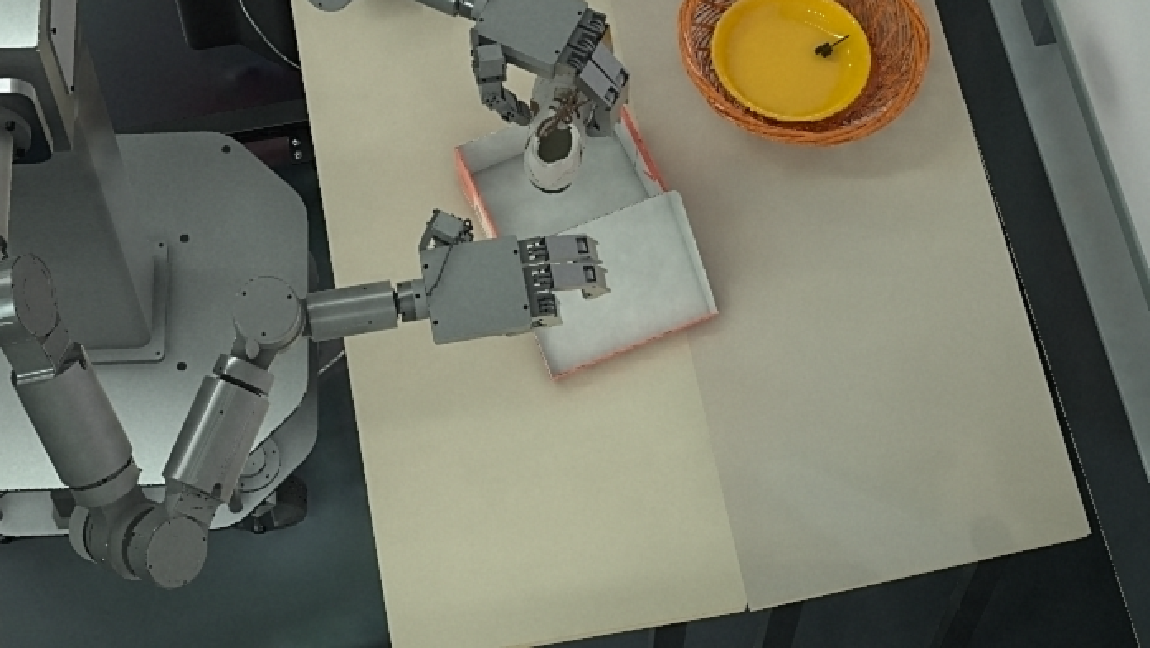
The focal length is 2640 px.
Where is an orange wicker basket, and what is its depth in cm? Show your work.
Position in the image: (815, 133)
Edge pixels: (679, 8), (925, 70)
Size in the image = √((925 − 679)² + (70 − 8)²) = 254 px
Actual size ≈ 31.1 cm
Distance from the camera = focal length × actual size / size in the image = 2640 × 31.1 / 254 = 323.2 cm
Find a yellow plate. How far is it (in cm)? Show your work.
Position in the image: (787, 86)
Edge pixels: (712, 54), (870, 54)
Size in the image = 870 − 712 = 158 px
Actual size ≈ 19.7 cm
Distance from the camera = focal length × actual size / size in the image = 2640 × 19.7 / 158 = 329.2 cm
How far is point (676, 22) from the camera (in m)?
3.340
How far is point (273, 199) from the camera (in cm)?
359.3
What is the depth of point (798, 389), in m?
3.111
